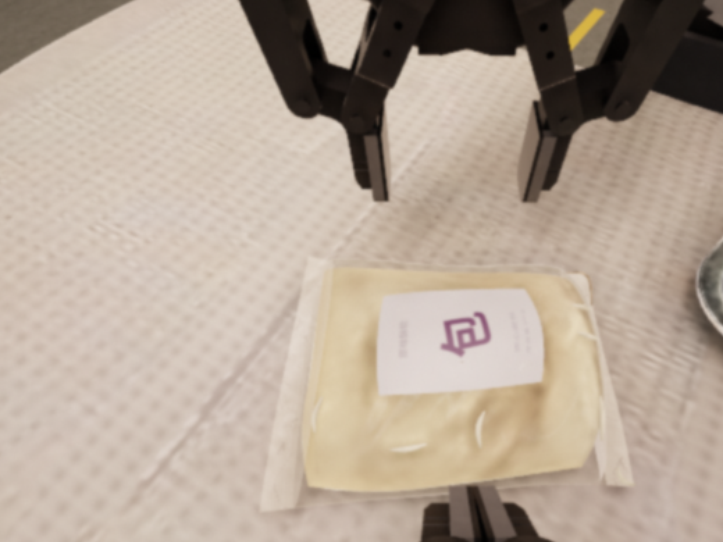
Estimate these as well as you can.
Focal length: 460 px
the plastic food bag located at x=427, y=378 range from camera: 16.1 cm.
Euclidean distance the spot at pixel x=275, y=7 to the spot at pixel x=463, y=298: 11.3 cm.
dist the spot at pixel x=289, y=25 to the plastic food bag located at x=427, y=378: 12.0 cm.
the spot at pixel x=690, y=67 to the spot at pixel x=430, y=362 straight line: 37.8 cm.
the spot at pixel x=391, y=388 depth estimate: 16.3 cm.
